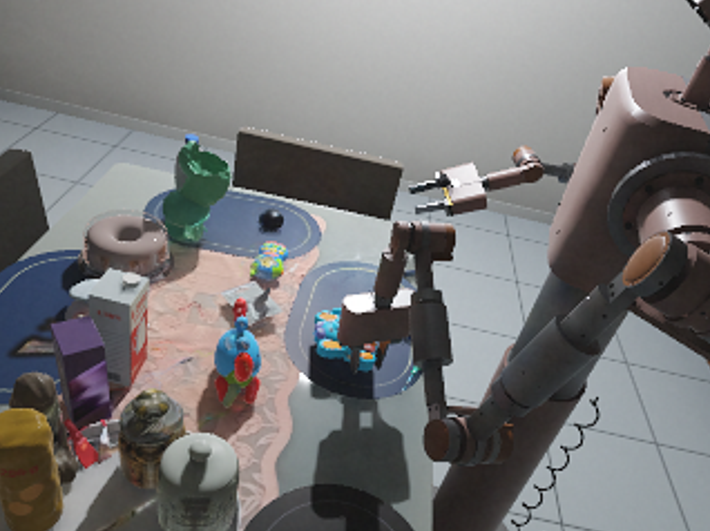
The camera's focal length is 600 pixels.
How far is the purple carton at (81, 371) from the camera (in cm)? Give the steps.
Real size ≈ 7.4 cm
Opposite edges: (58, 376), (106, 367)
Size in the image = √((106 − 58)² + (376 − 367)²) = 49 px
Distance = focal length × real size / size in the image = 600 × 7.4 / 49 = 90.6 cm
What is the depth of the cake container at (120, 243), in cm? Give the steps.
Real size ≈ 16.7 cm
Opposite edges: (82, 243), (166, 243)
Size in the image = 166 − 82 = 84 px
Distance = focal length × real size / size in the image = 600 × 16.7 / 84 = 119.3 cm
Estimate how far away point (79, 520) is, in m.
0.855
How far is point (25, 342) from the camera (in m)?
1.099
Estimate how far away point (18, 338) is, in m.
1.105
